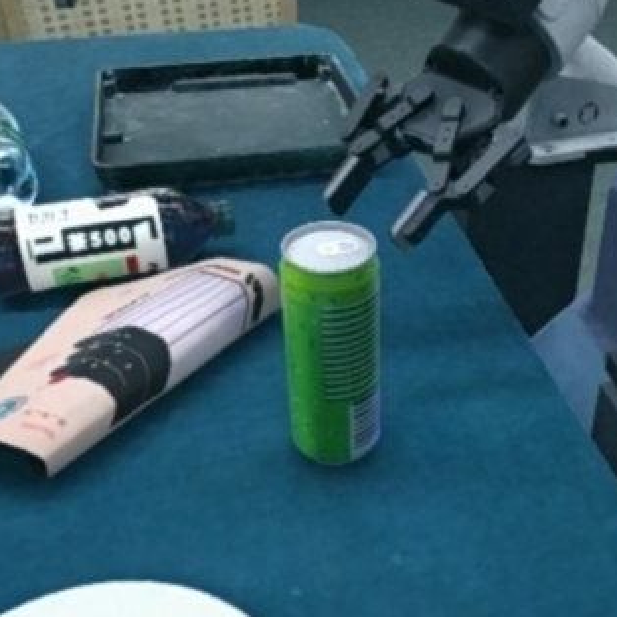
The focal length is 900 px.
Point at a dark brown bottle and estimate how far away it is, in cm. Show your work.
Position in the image: (119, 242)
Opposite edges: (92, 197), (104, 278)
Size in the image = √((104 - 92)² + (278 - 197)²) = 82 px
Actual size ≈ 6.4 cm
Depth = focal length × actual size / size in the image = 900 × 6.4 / 82 = 70.2 cm
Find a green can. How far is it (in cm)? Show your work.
Position in the image: (317, 341)
Opposite edges: (329, 221), (329, 464)
Size in the image = 464 - 221 = 243 px
Actual size ≈ 15.1 cm
Depth = focal length × actual size / size in the image = 900 × 15.1 / 243 = 55.9 cm
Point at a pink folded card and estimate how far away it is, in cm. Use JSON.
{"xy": [155, 349], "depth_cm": 59.4}
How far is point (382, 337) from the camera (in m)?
0.683
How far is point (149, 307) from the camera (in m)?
0.631
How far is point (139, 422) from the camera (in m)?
0.597
